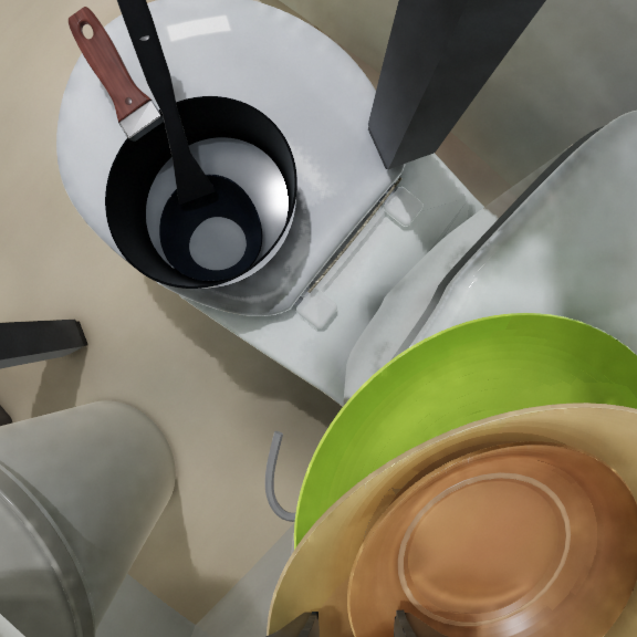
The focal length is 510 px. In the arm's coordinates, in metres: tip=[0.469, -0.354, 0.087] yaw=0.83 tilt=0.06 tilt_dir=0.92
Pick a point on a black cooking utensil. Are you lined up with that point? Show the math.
Black cooking utensil: at (195, 187)
Where the gripper would land: (353, 595)
Gap right in the image ≈ -0.138 m
Gap up in the image ≈ 0.231 m
Image right, in the arm's axes = (cos(yaw), sin(yaw)) = (cos(0.83), sin(0.83)) = (0.675, 0.738)
Image up, in the arm's axes = (-sin(yaw), cos(yaw)) = (-0.738, 0.675)
Move = gap right * image right + gap up * image up = -0.138 * (0.675, 0.738) + 0.231 * (-0.738, 0.675) = (-0.264, 0.054) m
New position = tip + move = (0.469, -0.354) + (-0.264, 0.054) = (0.205, -0.300) m
Distance to move = sqrt((-0.264)^2 + 0.054^2) = 0.269 m
Lined up (within 0.02 m)? 0.269 >= 0.02, so no
